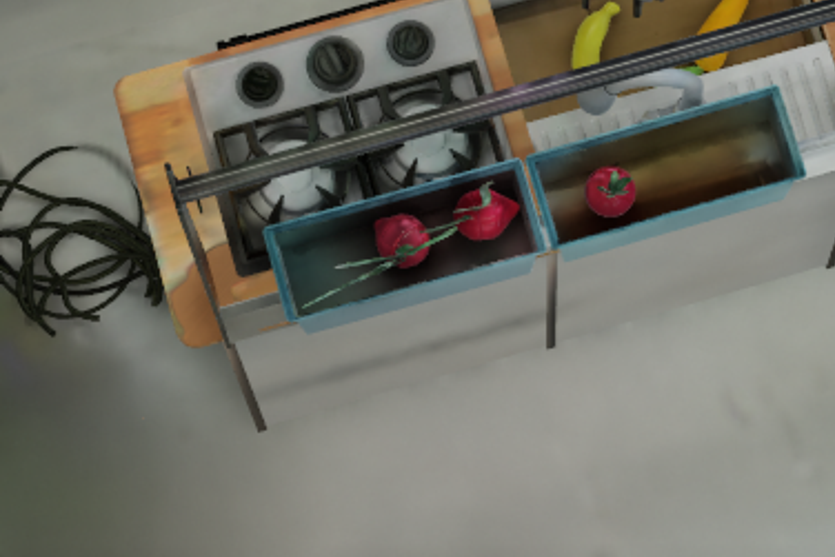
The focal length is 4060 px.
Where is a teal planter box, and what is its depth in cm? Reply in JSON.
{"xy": [749, 127], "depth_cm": 405.9}
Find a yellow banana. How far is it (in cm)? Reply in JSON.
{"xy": [587, 54], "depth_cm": 424.1}
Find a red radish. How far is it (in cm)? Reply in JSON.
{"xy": [405, 249], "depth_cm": 392.4}
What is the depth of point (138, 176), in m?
4.128
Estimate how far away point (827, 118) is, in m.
4.174
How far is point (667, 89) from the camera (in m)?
4.175
